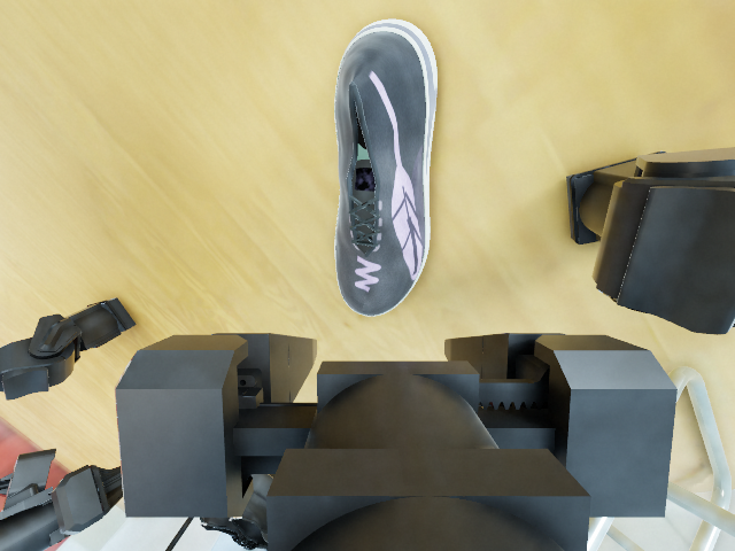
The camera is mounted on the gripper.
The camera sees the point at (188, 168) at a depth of 36.1 centimeters.
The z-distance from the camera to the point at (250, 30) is 27.6 centimeters.
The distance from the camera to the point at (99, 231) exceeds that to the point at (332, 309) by 6.0 centimeters.
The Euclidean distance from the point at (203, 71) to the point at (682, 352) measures 60.1 centimeters.
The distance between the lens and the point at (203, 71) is 30.5 centimeters.
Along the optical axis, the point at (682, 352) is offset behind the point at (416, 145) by 5.9 centimeters.
